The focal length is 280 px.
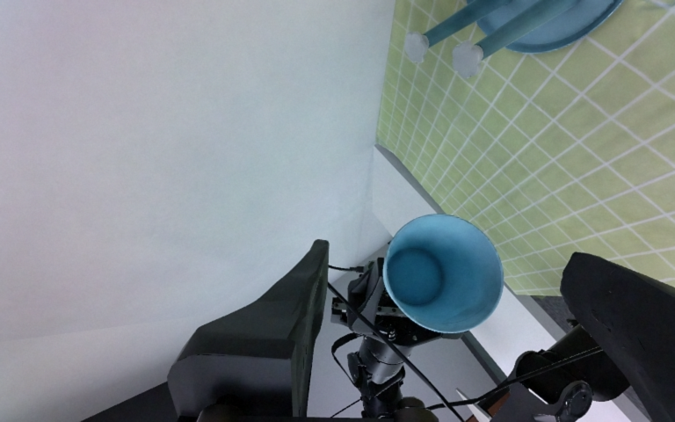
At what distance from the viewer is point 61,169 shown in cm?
36.4

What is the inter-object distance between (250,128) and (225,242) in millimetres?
453

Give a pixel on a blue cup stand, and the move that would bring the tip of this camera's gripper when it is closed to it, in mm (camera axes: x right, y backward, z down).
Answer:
[510, 24], offset (110, -133, -193)

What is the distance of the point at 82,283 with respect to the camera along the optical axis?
0.589 meters

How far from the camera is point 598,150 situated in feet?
1.094

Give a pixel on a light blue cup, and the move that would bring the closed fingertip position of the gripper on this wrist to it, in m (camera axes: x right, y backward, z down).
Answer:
[437,260], offset (0.045, -0.138, 0.023)

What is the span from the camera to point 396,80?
1.968 feet

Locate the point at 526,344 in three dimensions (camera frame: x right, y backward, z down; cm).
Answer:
(55.2, -80.9, 38.8)

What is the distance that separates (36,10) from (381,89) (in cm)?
57.8

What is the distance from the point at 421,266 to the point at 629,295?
0.168m

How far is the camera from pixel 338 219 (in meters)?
1.449

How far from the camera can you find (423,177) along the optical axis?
756 millimetres

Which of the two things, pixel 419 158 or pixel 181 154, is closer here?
pixel 181 154

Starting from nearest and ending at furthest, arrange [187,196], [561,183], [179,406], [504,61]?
[179,406] < [504,61] < [561,183] < [187,196]

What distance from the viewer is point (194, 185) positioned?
0.548m

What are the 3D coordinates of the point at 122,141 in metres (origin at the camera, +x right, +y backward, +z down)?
(-0.297, -0.383, -0.096)

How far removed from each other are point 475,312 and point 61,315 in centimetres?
87.2

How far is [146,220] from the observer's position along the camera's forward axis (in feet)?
1.795

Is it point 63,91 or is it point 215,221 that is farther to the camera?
point 215,221
